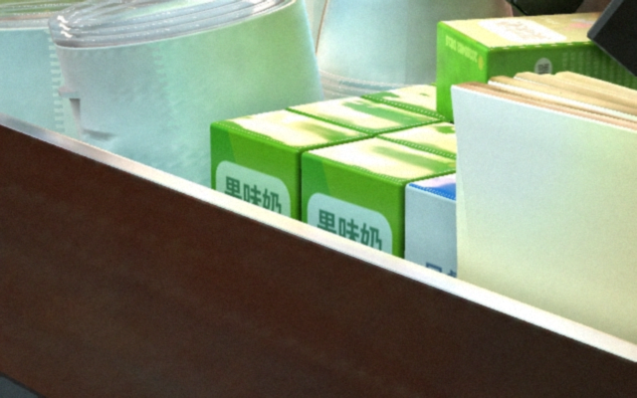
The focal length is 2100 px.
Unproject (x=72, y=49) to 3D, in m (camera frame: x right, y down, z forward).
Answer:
(-0.114, -0.069, 0.973)

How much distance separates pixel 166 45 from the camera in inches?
37.36

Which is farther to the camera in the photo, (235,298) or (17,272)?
(17,272)

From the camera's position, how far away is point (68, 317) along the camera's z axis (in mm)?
1005

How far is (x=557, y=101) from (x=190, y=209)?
0.21 meters

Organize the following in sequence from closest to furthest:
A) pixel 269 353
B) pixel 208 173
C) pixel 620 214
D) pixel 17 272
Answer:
pixel 620 214 < pixel 269 353 < pixel 208 173 < pixel 17 272

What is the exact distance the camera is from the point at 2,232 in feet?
3.43

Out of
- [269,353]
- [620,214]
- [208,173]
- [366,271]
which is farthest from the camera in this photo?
[208,173]

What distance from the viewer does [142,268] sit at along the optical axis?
94.2 cm

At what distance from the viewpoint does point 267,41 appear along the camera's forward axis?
3.166 ft

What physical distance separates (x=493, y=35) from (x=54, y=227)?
9.43 inches

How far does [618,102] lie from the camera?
2.440 ft

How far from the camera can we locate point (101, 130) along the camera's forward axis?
97.7 cm

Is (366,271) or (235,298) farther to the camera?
(235,298)

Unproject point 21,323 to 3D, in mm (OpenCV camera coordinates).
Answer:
(-148, 62, 1045)

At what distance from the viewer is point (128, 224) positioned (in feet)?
3.10

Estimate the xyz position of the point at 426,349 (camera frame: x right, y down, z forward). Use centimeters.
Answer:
(4.0, 5.6, 78.6)

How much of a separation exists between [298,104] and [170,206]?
0.322ft

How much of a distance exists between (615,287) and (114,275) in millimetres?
309

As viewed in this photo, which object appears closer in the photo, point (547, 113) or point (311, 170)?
point (547, 113)

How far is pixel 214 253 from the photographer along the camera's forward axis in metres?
0.89

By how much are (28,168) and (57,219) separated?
0.03m

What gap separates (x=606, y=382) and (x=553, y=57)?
0.696 ft
